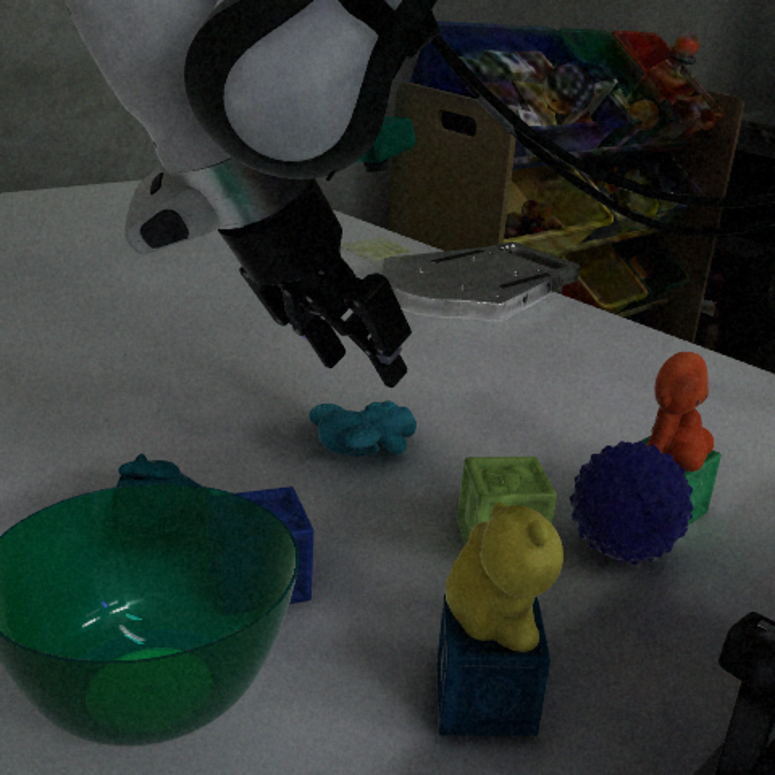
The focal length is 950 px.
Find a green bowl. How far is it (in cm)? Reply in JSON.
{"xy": [167, 606], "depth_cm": 54.9}
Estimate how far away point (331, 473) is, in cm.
73.8
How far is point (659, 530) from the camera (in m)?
0.64
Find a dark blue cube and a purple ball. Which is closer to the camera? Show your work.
Dark blue cube: pixel (488, 678), depth: about 49.4 cm
Purple ball: pixel (625, 493), depth: about 63.2 cm
Comparison: 49.4 < 63.2
Answer: dark blue cube
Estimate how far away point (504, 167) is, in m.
1.64
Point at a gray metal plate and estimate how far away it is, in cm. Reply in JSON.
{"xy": [522, 283], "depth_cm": 116.0}
